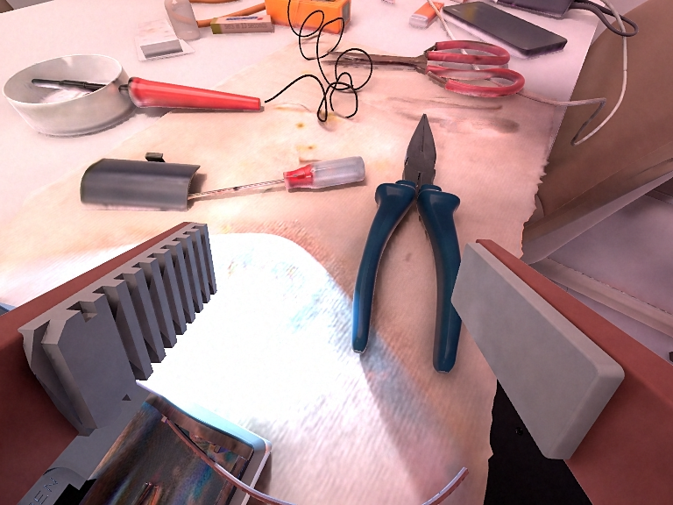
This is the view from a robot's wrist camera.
Query: Which is nearer to us in this shot, point (521, 206) or the blue handled pliers at (430, 205)?
Result: the blue handled pliers at (430, 205)
Query: Quick one: depth of the dark grey curved shell at (166, 183) in mm?
Result: 180 mm
Query: How far are the small screwdriver at (323, 179) and the blue handled pliers at (430, 205) from each other in mm?
Result: 72 mm
